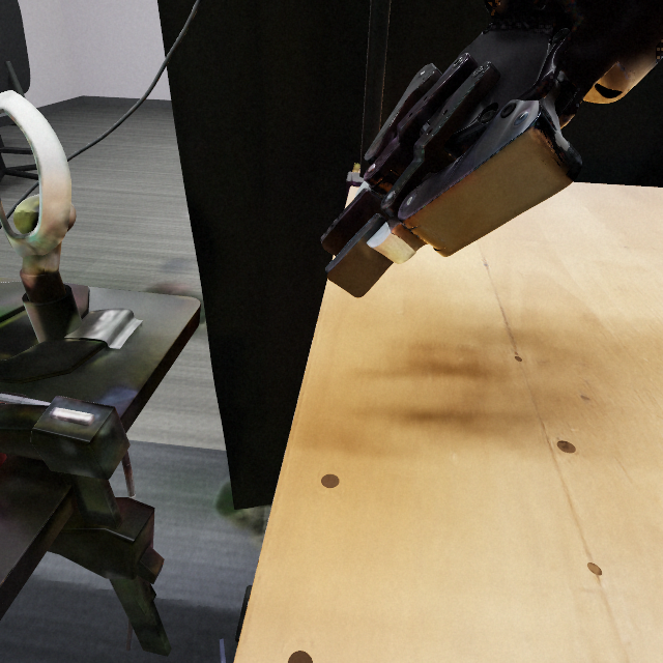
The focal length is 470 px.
**Question:** how much further back is the curved stand located at <34, 223> compared to point <384, 614>
1) 0.22 m
2) 0.12 m
**Answer:** 2)

**Question:** does the camera sit more than 0.75 m from point <347, 346>
1) Yes
2) No
**Answer:** 2)

**Question:** distance camera point <621, 320>
1) 0.37 m
2) 0.19 m
3) 0.05 m
4) 0.10 m
**Answer:** 1)

**Question:** farther from camera: point <36, 126> or point <564, 176>?
1) point <564, 176>
2) point <36, 126>
**Answer:** 2)

**Question:** In this picture, how far from the camera is point <312, 286>?
1) 0.21 m
2) 0.86 m
3) 0.42 m
**Answer:** 2)

**Question:** Less than 0.44 m from the camera: is that where point <81, 468> is?
1) Yes
2) No
**Answer:** 1)

